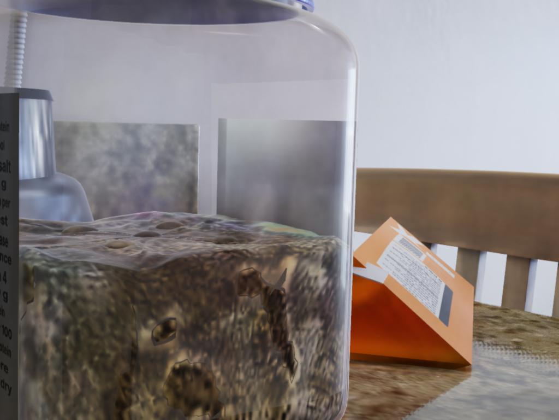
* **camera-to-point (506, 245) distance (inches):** 28.2
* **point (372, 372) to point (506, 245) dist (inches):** 14.0
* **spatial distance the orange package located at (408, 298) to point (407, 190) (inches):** 14.5
